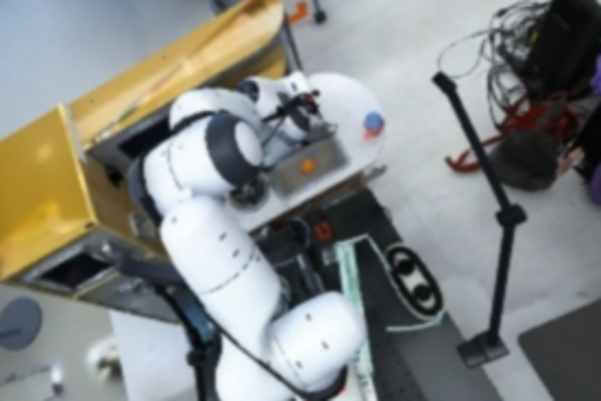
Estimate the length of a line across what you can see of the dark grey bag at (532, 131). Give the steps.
Physical size ≈ 36.5 cm
Edges: (507, 185), (549, 96)
Apparent size = √((549 - 507)² + (185 - 96)²) = 98 px
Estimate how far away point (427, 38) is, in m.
2.15
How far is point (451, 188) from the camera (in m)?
1.86
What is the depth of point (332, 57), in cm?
226.8
